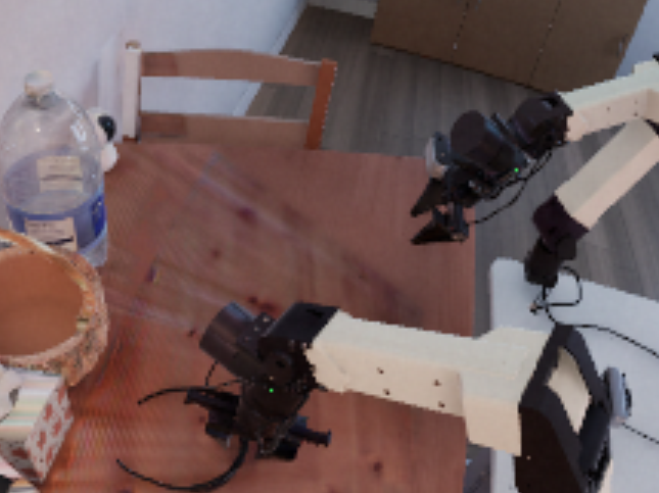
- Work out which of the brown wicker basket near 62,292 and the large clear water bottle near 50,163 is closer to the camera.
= large clear water bottle
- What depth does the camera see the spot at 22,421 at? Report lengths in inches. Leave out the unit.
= 23.9
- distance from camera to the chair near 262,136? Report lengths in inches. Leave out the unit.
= 49.7
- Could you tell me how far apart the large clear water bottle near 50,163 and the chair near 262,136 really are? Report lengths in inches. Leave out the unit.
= 23.4
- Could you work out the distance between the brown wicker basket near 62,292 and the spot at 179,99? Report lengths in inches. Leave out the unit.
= 38.5
